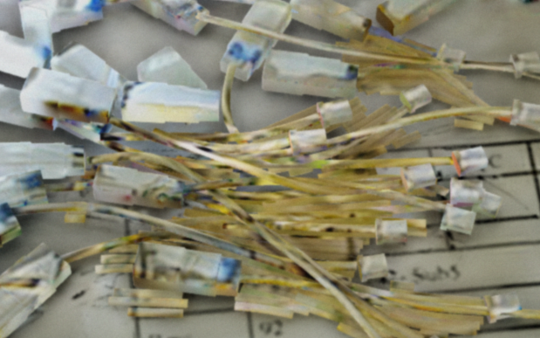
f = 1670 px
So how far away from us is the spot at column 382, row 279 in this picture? approximately 20.5 inches
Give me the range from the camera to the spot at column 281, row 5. approximately 22.4 inches
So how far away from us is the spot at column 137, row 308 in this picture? approximately 20.2 inches
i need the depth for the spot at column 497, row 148 approximately 21.6 inches
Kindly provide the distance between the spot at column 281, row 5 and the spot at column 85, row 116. approximately 3.3 inches
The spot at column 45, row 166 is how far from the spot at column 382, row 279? approximately 4.4 inches
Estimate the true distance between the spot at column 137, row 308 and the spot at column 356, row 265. approximately 2.7 inches
